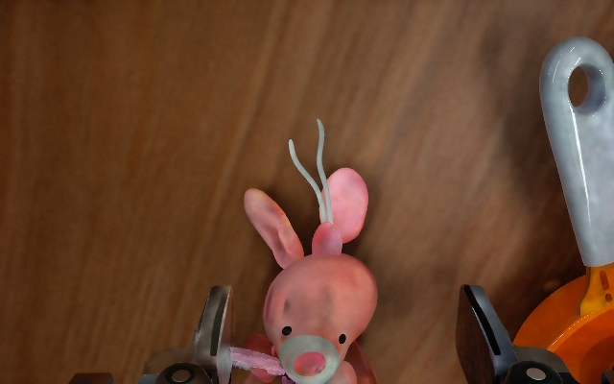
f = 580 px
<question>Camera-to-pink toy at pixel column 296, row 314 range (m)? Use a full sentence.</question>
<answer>Along the camera's viewing axis, the pink toy at pixel column 296, row 314 is 0.166 m out.</answer>
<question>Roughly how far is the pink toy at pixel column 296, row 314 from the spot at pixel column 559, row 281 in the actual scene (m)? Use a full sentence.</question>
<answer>The distance separating the pink toy at pixel column 296, row 314 and the spot at pixel column 559, row 281 is roughly 0.093 m.</answer>
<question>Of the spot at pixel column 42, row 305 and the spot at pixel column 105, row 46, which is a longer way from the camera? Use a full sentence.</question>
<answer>Given the spot at pixel column 42, row 305 and the spot at pixel column 105, row 46, the farther one from the lens is the spot at pixel column 42, row 305.</answer>
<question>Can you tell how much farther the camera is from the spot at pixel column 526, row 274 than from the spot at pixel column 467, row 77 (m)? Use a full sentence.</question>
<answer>Measured from the camera, the spot at pixel column 526, row 274 sits behind the spot at pixel column 467, row 77 by 0.027 m.</answer>
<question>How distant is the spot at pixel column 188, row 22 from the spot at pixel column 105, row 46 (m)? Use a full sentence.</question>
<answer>The spot at pixel column 188, row 22 lies at a distance from the spot at pixel column 105, row 46 of about 0.025 m.</answer>
